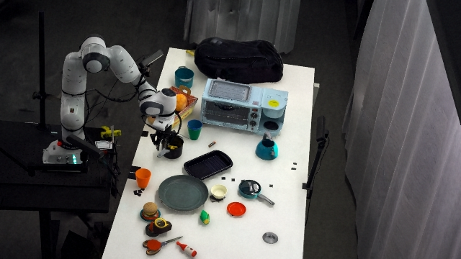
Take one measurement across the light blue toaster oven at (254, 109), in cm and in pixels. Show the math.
Actual size ≈ 45.4 cm
Edge pixels: (201, 100), (284, 115)
Size in pixels = sqrt((284 - 201)^2 + (115 - 100)^2) = 84 px
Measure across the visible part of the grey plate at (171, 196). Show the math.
Actual size ≈ 24.9 cm
Edge pixels: (158, 193), (208, 193)
Size in pixels = 208 - 158 = 50 px
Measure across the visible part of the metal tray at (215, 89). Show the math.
Actual size ≈ 22.7 cm
Edge pixels: (209, 86), (250, 94)
Size in pixels = sqrt((250 - 209)^2 + (94 - 86)^2) = 42 px
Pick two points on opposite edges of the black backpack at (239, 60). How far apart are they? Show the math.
Actual size ≈ 54.0 cm
Edge pixels: (194, 58), (282, 63)
Size in pixels = sqrt((282 - 194)^2 + (63 - 58)^2) = 88 px
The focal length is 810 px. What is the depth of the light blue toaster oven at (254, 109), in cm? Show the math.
Depth = focal length * actual size / size in pixels = 810 * 45.4 / 84 = 437.8 cm
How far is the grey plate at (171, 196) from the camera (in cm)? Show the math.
Depth = focal length * actual size / size in pixels = 810 * 24.9 / 50 = 403.4 cm
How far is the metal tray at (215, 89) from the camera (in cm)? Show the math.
Depth = focal length * actual size / size in pixels = 810 * 22.7 / 42 = 437.8 cm
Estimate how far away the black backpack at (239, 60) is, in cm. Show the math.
Depth = focal length * actual size / size in pixels = 810 * 54.0 / 88 = 497.0 cm
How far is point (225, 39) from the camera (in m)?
4.876
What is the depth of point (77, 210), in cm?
392.1
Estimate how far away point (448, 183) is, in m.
3.090
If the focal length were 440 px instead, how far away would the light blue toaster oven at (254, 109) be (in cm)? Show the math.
Depth = focal length * actual size / size in pixels = 440 * 45.4 / 84 = 237.8 cm
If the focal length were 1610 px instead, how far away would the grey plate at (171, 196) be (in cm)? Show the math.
Depth = focal length * actual size / size in pixels = 1610 * 24.9 / 50 = 801.8 cm
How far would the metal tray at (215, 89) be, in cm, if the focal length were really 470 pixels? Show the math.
Depth = focal length * actual size / size in pixels = 470 * 22.7 / 42 = 254.0 cm
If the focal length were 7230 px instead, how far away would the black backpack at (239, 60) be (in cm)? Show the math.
Depth = focal length * actual size / size in pixels = 7230 * 54.0 / 88 = 4436.6 cm
